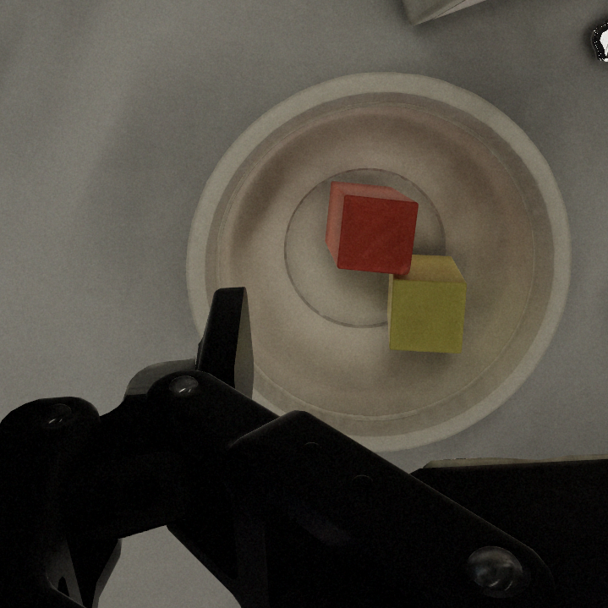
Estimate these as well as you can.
The picture puts the yellow block at (440,309) at a depth of 287 millimetres.
Of point (435,27) and the red block at (358,211), the more distant from the viewpoint is point (435,27).
The depth of point (294,440) is 92 millimetres.
